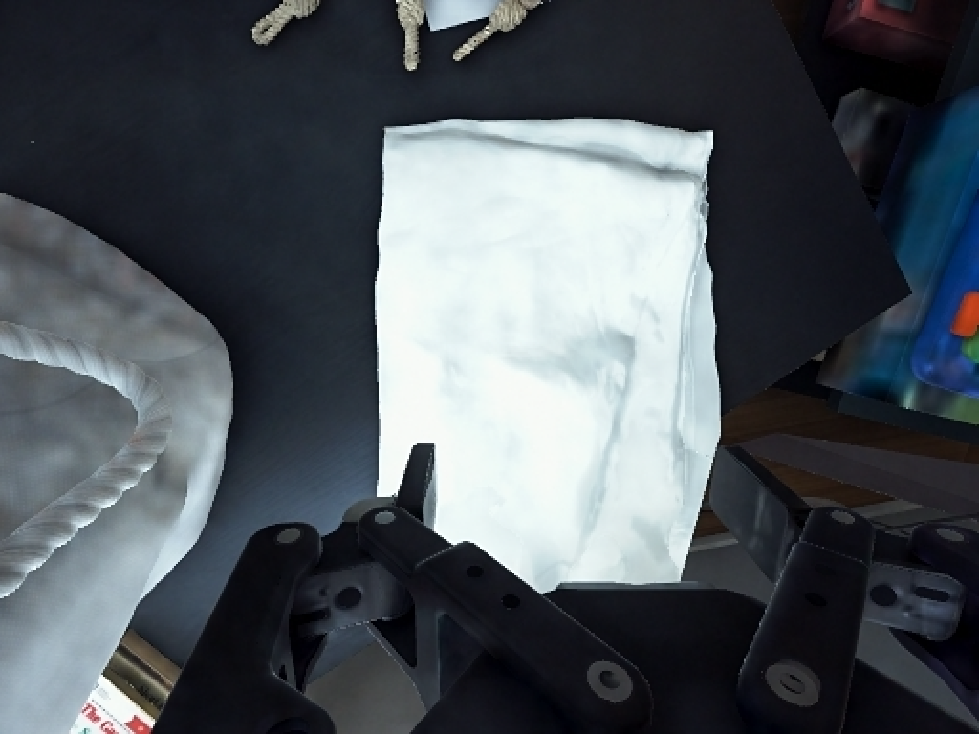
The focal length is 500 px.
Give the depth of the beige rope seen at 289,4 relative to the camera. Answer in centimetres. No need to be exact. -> 34 cm.
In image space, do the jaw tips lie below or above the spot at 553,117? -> Below.
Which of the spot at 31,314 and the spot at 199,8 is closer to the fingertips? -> The spot at 31,314.
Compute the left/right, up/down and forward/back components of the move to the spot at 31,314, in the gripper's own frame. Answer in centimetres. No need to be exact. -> Left 25 cm; up 3 cm; forward 9 cm.
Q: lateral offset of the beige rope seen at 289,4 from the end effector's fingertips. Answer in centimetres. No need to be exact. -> Left 16 cm.
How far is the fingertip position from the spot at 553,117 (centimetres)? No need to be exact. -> 30 cm.
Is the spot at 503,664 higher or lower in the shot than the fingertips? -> Lower.
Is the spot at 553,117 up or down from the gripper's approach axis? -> Up.
